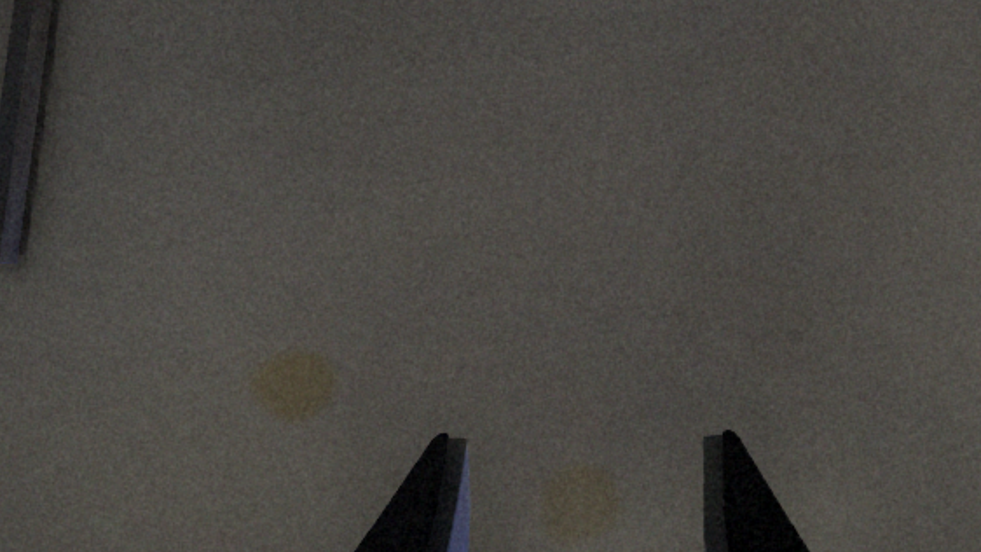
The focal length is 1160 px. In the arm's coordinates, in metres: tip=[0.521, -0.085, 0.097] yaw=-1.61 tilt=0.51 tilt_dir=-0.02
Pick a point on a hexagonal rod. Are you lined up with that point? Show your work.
Hexagonal rod: at (37, 4)
Going straight down, the gripper lands at: (603, 313)
Offset right in the image ≈ -0.078 m
Offset up in the image ≈ 0.050 m
Image right, in the arm's axes = (cos(yaw), sin(yaw)) = (cos(-1.61), sin(-1.61)) = (-0.039, -0.999)
Image up, in the arm's axes = (-sin(yaw), cos(yaw)) = (0.999, -0.039)
Move = offset right × image right + offset up × image up = -0.078 × (-0.039, -0.999) + 0.050 × (0.999, -0.039) = (0.053, 0.076) m
Target = tip + move = (0.521, -0.085) + (0.053, 0.076) = (0.574, -0.009) m
Distance to move = √(0.053² + 0.076²) = 0.093 m
Lined up (within 0.02 m)? 0.093 ≥ 0.02, so no
